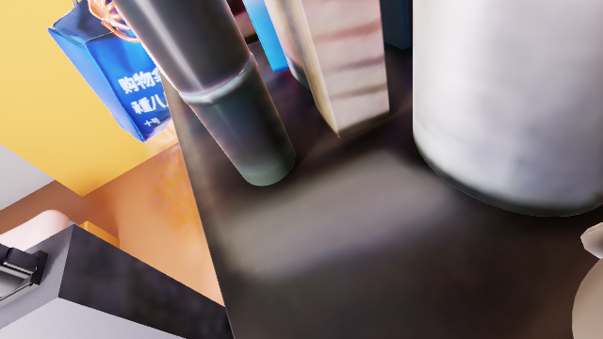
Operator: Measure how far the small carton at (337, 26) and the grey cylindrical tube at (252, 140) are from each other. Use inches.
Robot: It comes to 1.3 inches.
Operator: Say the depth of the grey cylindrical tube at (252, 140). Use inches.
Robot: About 2.8 inches.
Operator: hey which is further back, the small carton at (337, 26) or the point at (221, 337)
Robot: The point at (221, 337) is further.
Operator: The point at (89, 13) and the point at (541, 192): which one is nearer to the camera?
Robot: Pretty sure it's the point at (541, 192).
